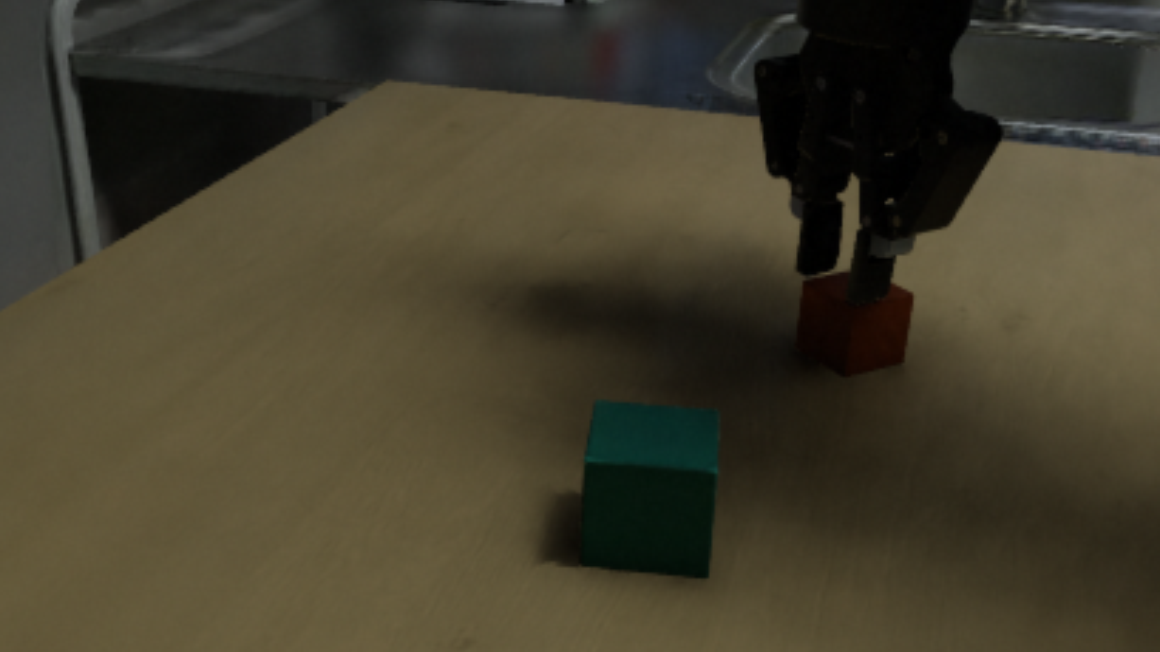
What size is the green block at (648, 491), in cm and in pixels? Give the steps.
Actual span ≈ 6.7 cm
Opposite edges: (642, 572), (655, 405)
Apparent span = sqrt((655 - 642)^2 + (572 - 405)^2) = 168 px
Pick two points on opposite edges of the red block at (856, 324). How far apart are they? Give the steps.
Actual span ≈ 5.3 cm
Opposite edges: (800, 316), (907, 332)
Apparent span = sqrt((907 - 800)^2 + (332 - 316)^2) = 108 px
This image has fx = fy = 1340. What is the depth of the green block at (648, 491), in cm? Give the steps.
Depth = focal length * actual span / apparent span = 1340 * 6.7 / 168 = 53.4 cm
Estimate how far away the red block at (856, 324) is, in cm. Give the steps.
Depth = focal length * actual span / apparent span = 1340 * 5.3 / 108 = 65.8 cm
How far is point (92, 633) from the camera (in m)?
0.502
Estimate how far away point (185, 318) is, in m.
0.750
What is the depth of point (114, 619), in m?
0.509
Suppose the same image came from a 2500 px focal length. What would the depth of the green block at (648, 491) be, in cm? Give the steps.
Depth = focal length * actual span / apparent span = 2500 * 6.7 / 168 = 99.7 cm
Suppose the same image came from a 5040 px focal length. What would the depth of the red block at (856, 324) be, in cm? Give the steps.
Depth = focal length * actual span / apparent span = 5040 * 5.3 / 108 = 247.3 cm
